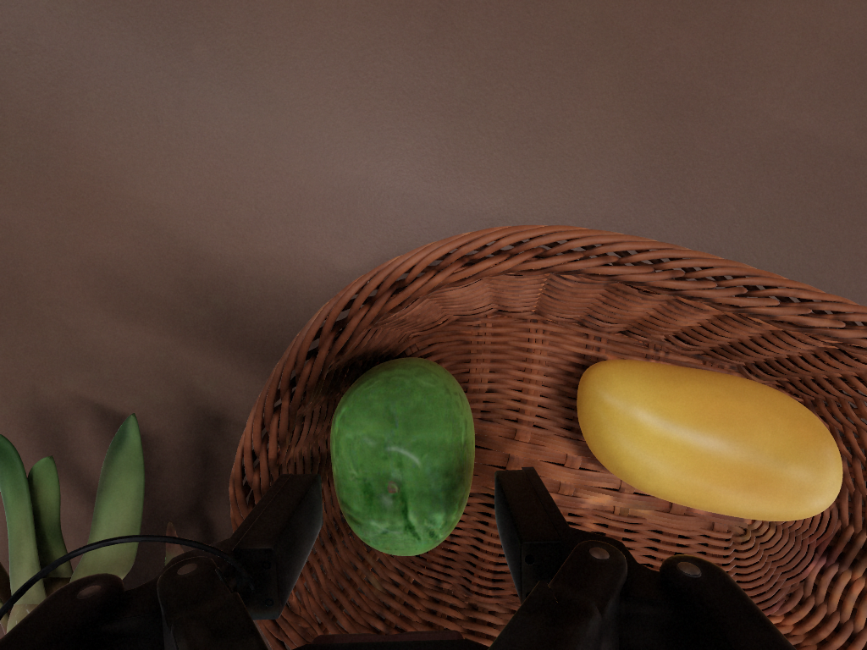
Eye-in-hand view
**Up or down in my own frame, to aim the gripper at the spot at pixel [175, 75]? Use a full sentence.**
For pointing at the spot at pixel [175, 75], the required vertical shift in the gripper's own frame is up.

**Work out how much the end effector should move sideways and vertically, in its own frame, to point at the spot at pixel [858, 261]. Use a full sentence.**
To center the spot at pixel [858, 261] on the tool axis, the gripper moves 24.8 centimeters to the right and 9.7 centimeters up.

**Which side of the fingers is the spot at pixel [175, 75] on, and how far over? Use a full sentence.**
The lateral shift required before the jaws line up with the spot at pixel [175, 75] is 12.6 centimeters to the left.

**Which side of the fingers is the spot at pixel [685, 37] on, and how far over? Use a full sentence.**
The lateral shift required before the jaws line up with the spot at pixel [685, 37] is 14.3 centimeters to the right.

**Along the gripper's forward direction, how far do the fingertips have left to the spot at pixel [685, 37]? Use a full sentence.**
Measured along the approach axis, the fingertips are short of the spot at pixel [685, 37] by 6.0 centimeters.

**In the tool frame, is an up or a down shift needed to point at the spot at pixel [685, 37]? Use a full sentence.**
In the end effector's frame, pointing straight at the spot at pixel [685, 37] requires the gripper to move up.

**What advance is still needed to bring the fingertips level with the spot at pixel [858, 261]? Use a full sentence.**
Moving straight along its axis, the tool tip reaches the level of the spot at pixel [858, 261] after 6.3 centimeters.

